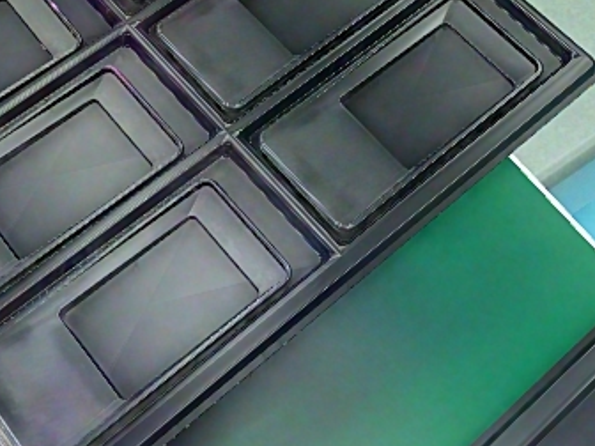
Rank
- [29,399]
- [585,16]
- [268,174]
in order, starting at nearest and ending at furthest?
1. [29,399]
2. [268,174]
3. [585,16]

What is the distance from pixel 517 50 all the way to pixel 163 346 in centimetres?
18.5

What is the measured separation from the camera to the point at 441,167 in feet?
1.097

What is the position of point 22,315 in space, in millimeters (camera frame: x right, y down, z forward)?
(-99, 33, 327)

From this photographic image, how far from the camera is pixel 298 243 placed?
0.334 metres

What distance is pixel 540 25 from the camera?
0.355 m

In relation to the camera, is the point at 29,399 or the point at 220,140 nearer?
the point at 29,399

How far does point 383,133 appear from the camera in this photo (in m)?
0.348

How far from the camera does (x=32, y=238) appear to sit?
345mm

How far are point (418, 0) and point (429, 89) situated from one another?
4.2 cm

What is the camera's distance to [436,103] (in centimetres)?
35.1

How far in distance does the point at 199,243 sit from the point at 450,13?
0.144 metres

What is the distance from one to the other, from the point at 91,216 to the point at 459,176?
142 mm

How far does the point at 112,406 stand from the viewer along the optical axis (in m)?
0.312

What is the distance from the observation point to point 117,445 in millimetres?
306

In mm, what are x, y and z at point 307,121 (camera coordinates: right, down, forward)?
(4, -41, 347)

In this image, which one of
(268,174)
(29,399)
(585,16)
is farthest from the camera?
(585,16)

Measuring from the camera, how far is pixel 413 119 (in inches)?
13.76

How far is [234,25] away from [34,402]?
0.551 ft

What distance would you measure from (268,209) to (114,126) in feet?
0.244

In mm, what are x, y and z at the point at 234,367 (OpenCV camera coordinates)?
(-22, 51, 313)

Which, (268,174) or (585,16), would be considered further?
(585,16)
